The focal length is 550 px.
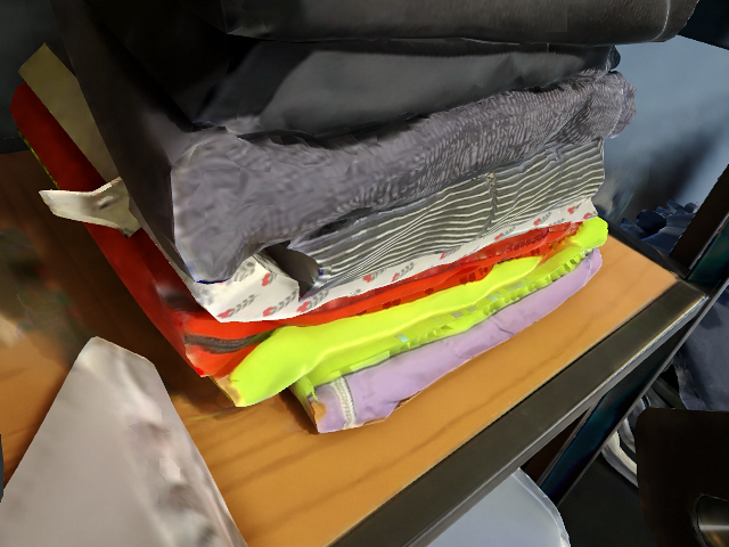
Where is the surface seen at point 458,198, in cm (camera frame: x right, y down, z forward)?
(3.8, -3.0, 22.0)

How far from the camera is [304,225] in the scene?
17.0cm

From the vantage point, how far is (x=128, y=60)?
187mm

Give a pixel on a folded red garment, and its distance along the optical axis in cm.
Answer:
[136,254], 21.9 cm

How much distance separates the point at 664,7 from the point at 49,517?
0.309 m

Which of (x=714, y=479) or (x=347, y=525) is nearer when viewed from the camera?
(x=714, y=479)

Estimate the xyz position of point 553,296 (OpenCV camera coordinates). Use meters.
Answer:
(0.106, 0.013, 0.310)

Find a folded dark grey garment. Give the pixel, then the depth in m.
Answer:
[202,72], 0.151 m

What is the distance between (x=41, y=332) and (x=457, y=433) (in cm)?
18.6

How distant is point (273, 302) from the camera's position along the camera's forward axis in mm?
199

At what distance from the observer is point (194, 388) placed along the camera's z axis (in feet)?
0.762

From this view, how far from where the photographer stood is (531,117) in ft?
0.745

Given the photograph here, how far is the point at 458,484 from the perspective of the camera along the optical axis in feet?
0.716

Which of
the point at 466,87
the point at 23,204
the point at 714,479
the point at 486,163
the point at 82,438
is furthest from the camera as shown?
the point at 23,204

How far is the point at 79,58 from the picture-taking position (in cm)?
22.1

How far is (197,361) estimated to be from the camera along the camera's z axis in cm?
19.8

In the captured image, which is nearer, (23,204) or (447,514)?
(447,514)

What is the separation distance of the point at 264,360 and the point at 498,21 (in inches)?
5.81

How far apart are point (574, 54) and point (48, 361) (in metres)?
0.259

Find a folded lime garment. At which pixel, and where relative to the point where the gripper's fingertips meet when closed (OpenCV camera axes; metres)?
(275,356), offset (-0.028, 0.005, 0.130)
